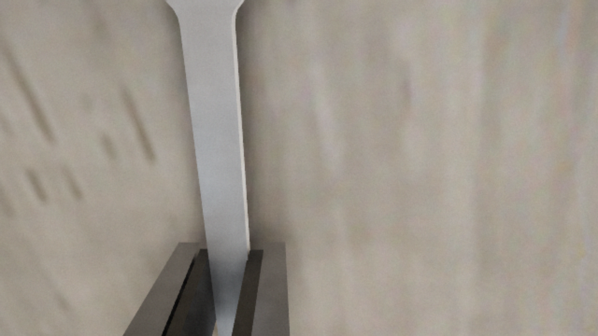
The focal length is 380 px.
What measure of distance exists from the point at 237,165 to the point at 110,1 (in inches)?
1.42

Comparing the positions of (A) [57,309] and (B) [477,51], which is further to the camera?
(A) [57,309]

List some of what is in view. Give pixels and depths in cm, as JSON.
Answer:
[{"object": "silver wrench", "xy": [224, 234], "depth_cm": 6.7}]

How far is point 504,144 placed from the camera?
0.250ft

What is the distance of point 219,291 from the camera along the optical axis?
0.073 meters

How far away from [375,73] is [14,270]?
93 mm

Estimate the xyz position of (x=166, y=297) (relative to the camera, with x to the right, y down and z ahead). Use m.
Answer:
(-0.021, 0.021, 0.060)

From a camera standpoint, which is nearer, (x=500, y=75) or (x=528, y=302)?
(x=500, y=75)

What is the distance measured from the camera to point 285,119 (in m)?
0.074

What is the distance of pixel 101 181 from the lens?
0.259 ft

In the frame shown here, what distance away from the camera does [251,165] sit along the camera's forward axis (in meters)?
0.078

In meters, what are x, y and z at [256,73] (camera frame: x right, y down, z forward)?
(-0.008, -0.018, 0.070)

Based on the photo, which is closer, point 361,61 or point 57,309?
point 361,61

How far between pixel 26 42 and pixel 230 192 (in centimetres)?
4.6

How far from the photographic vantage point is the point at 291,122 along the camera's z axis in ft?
0.242

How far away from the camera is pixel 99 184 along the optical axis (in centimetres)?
7.9

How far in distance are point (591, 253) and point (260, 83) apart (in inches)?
3.39

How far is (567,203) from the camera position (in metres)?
0.083
